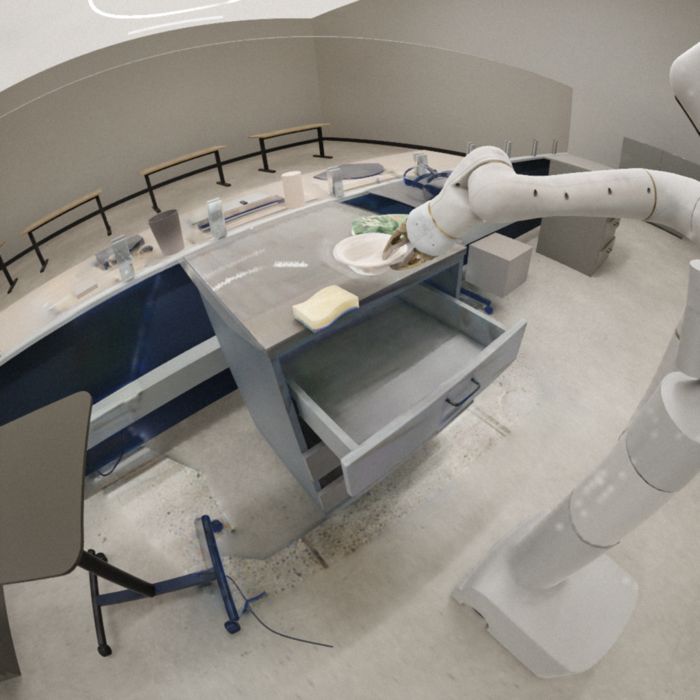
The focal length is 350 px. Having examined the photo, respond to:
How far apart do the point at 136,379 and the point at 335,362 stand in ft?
2.92

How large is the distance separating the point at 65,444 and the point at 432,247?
2.563ft

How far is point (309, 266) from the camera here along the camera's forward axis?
84.2 cm

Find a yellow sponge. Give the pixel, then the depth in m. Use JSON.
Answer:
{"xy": [328, 303], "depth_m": 0.657}

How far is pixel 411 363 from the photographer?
897 millimetres

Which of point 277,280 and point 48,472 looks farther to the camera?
point 277,280

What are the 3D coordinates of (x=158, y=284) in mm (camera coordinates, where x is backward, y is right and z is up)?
(-1117, -701, 239)

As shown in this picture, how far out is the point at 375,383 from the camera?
0.85m

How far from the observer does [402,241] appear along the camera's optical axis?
593 mm

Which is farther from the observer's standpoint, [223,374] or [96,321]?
[223,374]

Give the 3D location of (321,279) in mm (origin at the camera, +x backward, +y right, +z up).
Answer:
(-787, -66, 164)

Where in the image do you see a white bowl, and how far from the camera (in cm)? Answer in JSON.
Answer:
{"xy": [358, 258], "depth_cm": 73.2}

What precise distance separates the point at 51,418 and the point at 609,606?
1494 mm

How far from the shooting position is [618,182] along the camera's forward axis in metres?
0.37

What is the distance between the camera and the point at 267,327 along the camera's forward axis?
2.183ft

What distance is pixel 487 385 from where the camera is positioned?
32.70 inches

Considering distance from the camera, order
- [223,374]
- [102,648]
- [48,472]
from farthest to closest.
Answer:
[223,374] > [102,648] > [48,472]

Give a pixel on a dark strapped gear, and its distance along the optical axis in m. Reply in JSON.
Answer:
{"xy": [430, 191], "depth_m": 1.219}

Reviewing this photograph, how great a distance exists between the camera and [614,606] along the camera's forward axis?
0.57m

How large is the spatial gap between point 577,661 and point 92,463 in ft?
6.38
